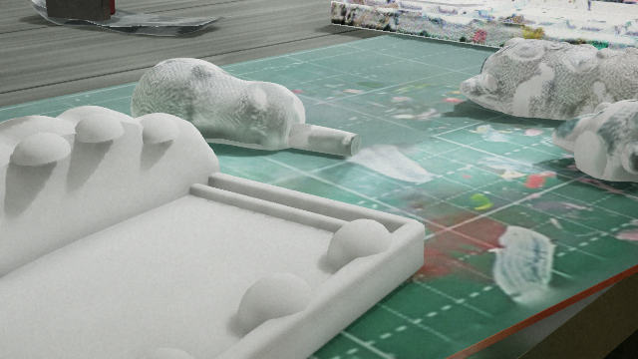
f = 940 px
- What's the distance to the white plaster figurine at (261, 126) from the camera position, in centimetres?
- ~39.3 cm.
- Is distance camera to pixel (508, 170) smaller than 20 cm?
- Nope.
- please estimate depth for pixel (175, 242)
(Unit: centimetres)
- ~28.1 cm.
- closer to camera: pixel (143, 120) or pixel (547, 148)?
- Pixel (143, 120).
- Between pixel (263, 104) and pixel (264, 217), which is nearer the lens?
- Pixel (264, 217).
